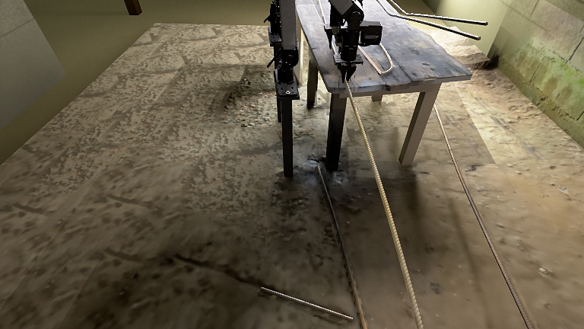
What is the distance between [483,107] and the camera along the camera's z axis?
2010 millimetres

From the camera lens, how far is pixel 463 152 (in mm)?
1696

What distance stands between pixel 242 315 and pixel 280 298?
0.476 feet

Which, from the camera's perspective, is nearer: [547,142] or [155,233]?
[155,233]

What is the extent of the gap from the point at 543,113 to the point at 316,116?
4.537ft

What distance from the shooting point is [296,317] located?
108.6cm

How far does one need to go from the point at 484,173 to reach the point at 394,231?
1.140 meters

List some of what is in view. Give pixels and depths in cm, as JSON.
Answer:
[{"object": "thin ribbed rod", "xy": [338, 314], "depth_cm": 107.4}, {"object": "long ribbed rod", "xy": [381, 189], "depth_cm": 81.9}, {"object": "dark rod", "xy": [346, 260], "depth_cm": 122.0}]

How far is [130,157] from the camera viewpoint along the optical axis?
1695 mm

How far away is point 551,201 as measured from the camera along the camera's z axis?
144.0 cm

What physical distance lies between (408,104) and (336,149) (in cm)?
83.3

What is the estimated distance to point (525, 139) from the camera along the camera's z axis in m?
1.770

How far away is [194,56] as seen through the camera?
8.395ft

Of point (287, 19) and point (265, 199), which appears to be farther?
point (265, 199)

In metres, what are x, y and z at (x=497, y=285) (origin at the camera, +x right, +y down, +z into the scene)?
(0.761, 0.446, 1.148)

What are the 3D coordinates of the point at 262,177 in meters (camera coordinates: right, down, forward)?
(-0.148, 0.064, 1.571)

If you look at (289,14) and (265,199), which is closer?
(289,14)

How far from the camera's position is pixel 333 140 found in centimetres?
145.2
